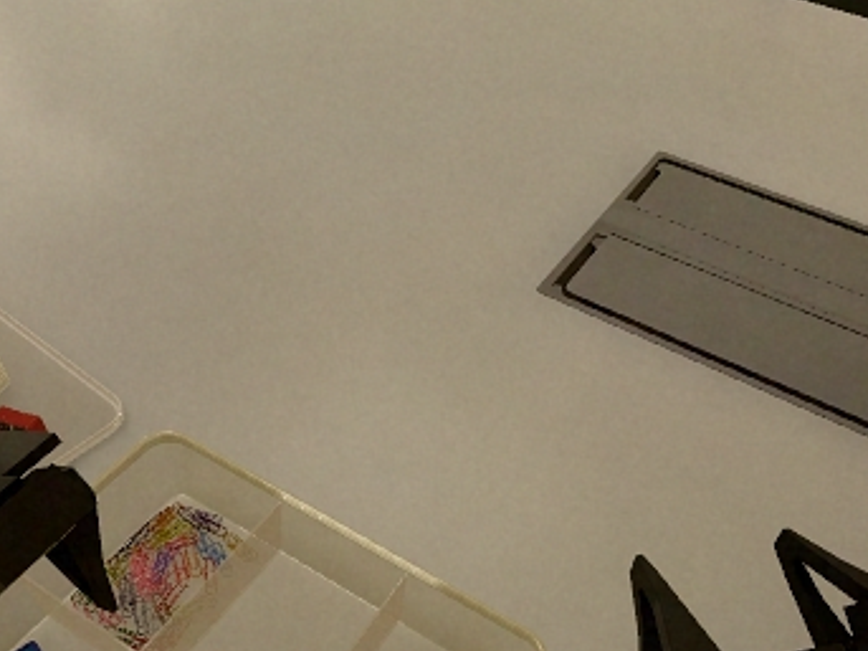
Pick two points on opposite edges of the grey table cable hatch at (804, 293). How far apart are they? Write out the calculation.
Actual size ≈ 20.0 cm
Opposite edges: (762, 389), (839, 215)
Apparent size = √((839 - 762)² + (389 - 215)²) = 190 px
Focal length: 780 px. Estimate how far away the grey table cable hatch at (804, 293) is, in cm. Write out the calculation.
Distance = focal length × actual size / apparent size = 780 × 20.0 / 190 = 82.1 cm
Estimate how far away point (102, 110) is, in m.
0.87
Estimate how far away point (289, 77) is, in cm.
95.3
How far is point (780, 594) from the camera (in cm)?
53.3
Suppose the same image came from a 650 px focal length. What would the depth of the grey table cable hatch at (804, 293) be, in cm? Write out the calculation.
Distance = focal length × actual size / apparent size = 650 × 20.0 / 190 = 68.4 cm
